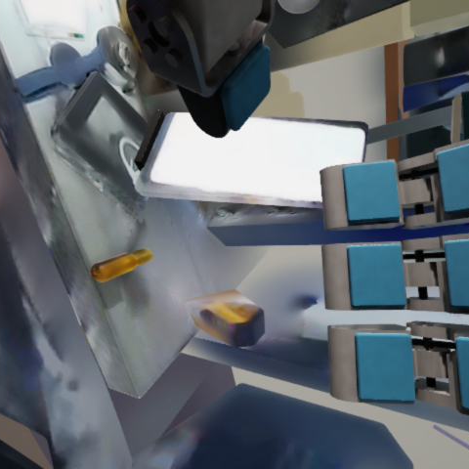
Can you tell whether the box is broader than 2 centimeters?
yep
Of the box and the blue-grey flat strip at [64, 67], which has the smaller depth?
blue-grey flat strip
